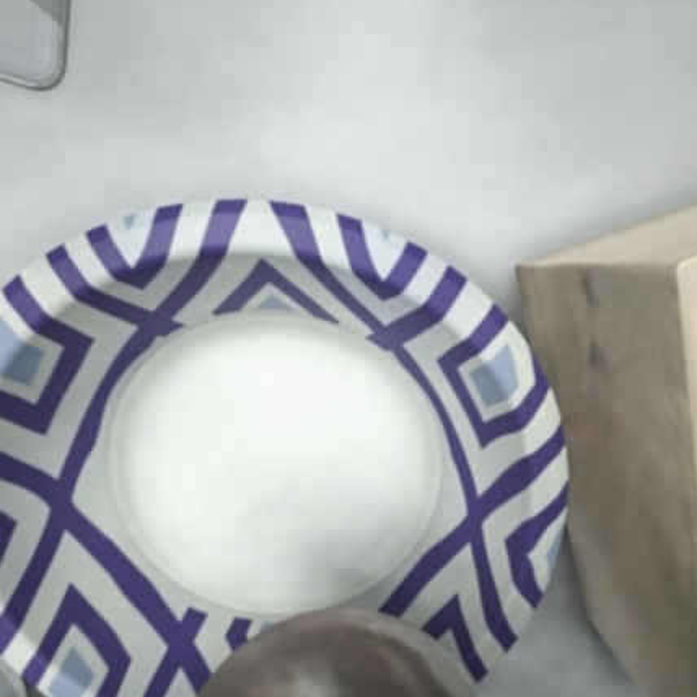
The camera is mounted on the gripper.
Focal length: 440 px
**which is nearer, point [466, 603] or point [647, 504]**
Looks like point [647, 504].

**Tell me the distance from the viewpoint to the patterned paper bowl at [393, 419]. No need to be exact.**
The patterned paper bowl at [393, 419] sits about 13 cm away.

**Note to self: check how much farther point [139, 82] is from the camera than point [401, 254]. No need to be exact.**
Estimated 3 cm.

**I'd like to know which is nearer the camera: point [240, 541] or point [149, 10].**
Point [149, 10] is nearer.

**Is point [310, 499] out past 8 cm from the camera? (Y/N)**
Y

